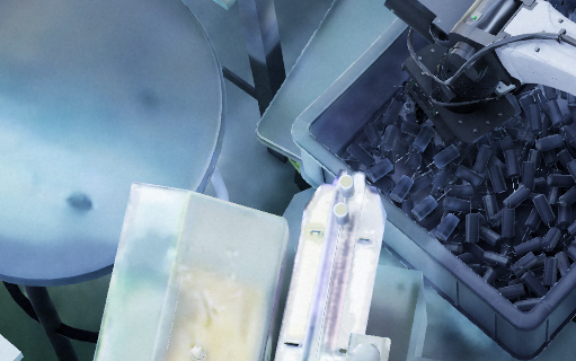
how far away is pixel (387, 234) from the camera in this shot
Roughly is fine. 2.6 metres
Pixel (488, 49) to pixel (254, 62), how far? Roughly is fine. 0.6 metres
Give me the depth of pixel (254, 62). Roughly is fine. 3.0 metres
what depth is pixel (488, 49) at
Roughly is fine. 2.4 metres
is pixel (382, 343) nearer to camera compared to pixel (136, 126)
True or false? true
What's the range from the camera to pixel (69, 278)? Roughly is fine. 2.6 metres
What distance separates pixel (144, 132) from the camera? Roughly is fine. 2.7 metres
